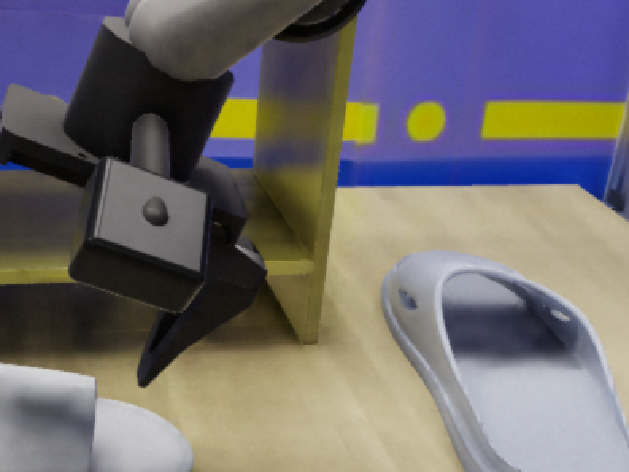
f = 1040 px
Operator: Which is farther from the spot the photo was taken from, the light grey blue slipper @ (86, 458) or pixel (194, 282)?
Robot: From the camera's viewpoint, the farther of the light grey blue slipper @ (86, 458) and pixel (194, 282) is the light grey blue slipper @ (86, 458).
Operator: What's the depth of pixel (158, 116) in this frame, in millimetres?
Robot: In this image, the depth of pixel (158, 116) is roughly 393 mm.
Operator: I'm checking: pixel (491, 283) further than 440 mm from the camera?
Robot: Yes.
Operator: Tell me the distance from the viewpoint to pixel (137, 247). Give it in millimetres.
Robot: The image puts pixel (137, 247) at a depth of 329 mm.
Operator: checking depth order, pixel (178, 143) or pixel (470, 437) nearer the camera?
Robot: Of pixel (178, 143) and pixel (470, 437), the one in front from the camera's view is pixel (178, 143).
Operator: How far away does pixel (602, 448) sit from the point where this was shot, in millimetres?
Robot: The camera is separated from pixel (602, 448) by 522 mm.
